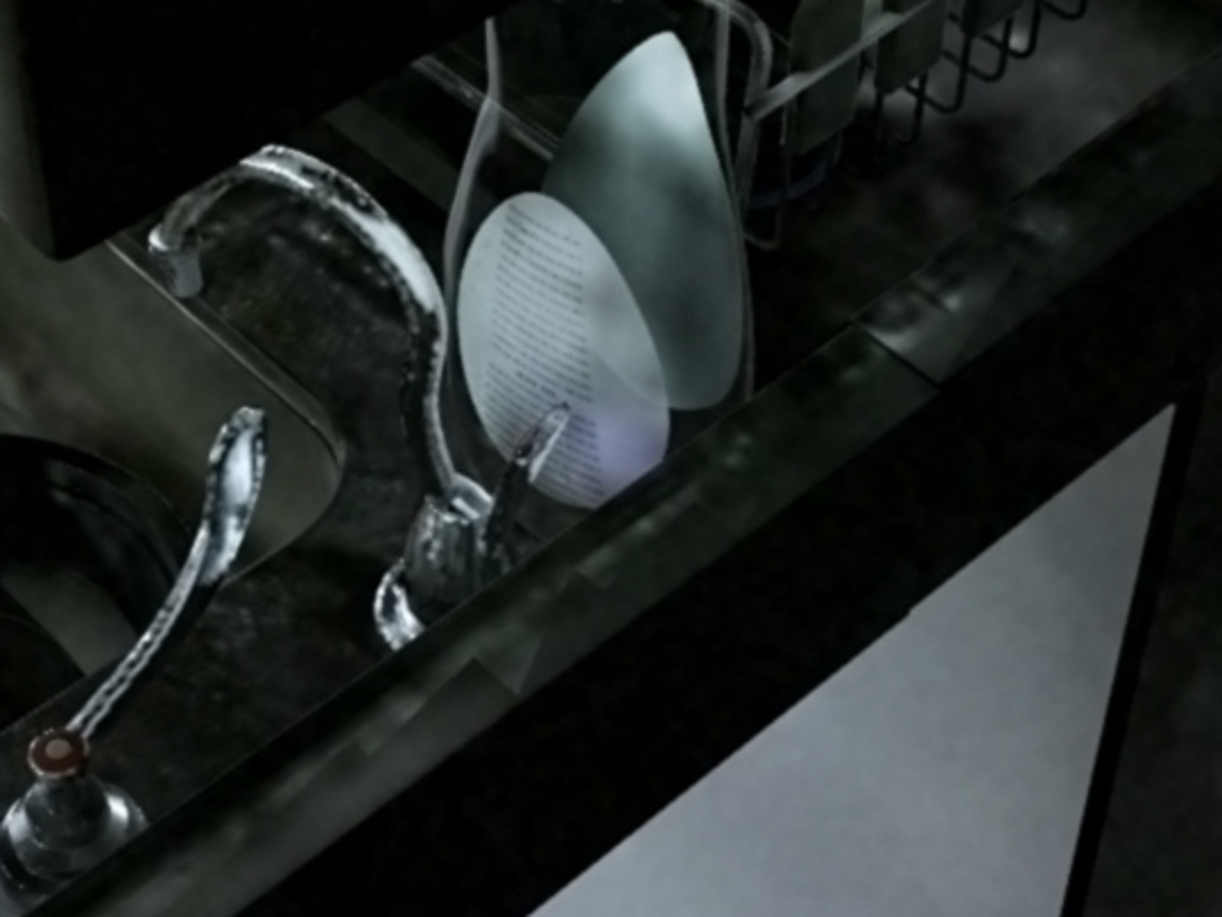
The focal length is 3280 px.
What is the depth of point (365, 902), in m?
0.854
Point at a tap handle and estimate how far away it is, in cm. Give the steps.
Pixel: (243, 431)
Edges: (45, 797), (266, 432)
Size in the image = sqrt((266 - 45)^2 + (797 - 432)^2) = 427 px
Real size: about 11.7 cm
Depth = focal length * real size / size in the image = 3280 * 11.7 / 427 = 89.9 cm
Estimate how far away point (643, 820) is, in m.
0.956
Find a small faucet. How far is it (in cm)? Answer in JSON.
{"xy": [453, 535], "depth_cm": 96.7}
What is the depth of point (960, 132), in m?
1.153
